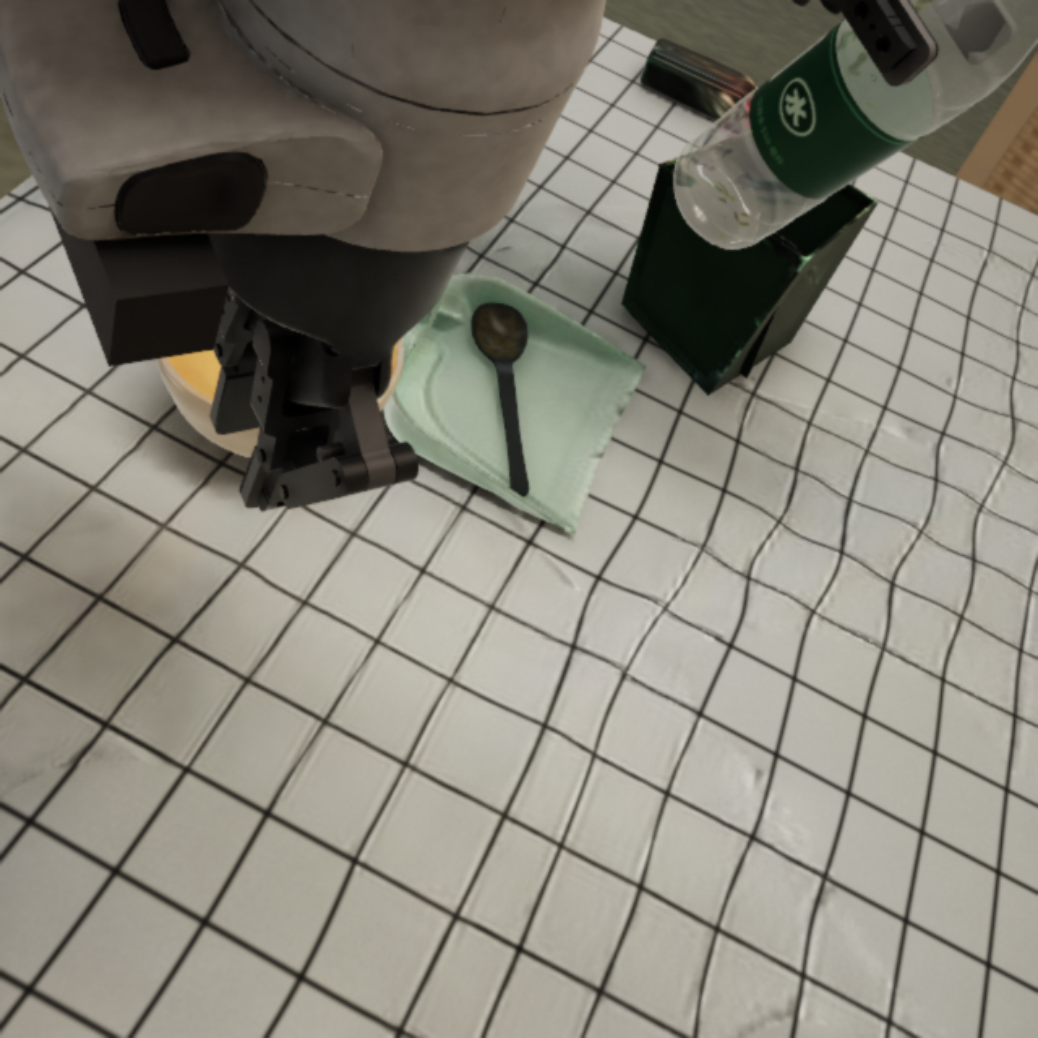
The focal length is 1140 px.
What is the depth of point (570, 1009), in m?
0.441
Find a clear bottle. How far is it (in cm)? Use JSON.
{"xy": [772, 145], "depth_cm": 51.5}
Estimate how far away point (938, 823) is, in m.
0.543
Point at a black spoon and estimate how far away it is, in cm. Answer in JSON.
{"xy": [497, 326], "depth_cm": 67.1}
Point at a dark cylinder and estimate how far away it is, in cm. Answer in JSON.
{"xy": [706, 78], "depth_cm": 89.2}
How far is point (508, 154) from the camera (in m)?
0.262
